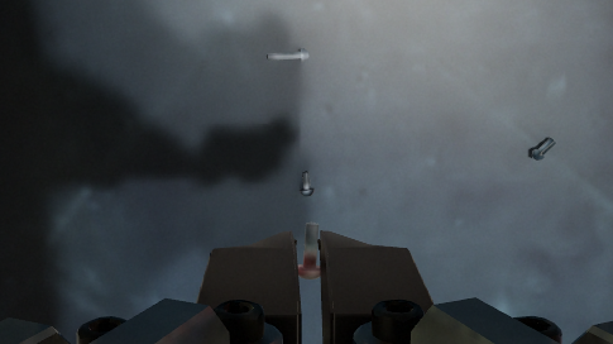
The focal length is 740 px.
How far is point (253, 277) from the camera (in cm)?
9.7
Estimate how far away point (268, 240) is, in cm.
12.2
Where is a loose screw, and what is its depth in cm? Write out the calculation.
Position in the image: (311, 248)
Edge pixels: (309, 222), (309, 279)
Size in pixels = 279 - 222 = 57 px
Physical size ≈ 1.1 cm
Distance = focal length · physical size / size in pixels = 740 · 1.1 / 57 = 14.3 cm
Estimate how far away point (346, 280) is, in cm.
9.6
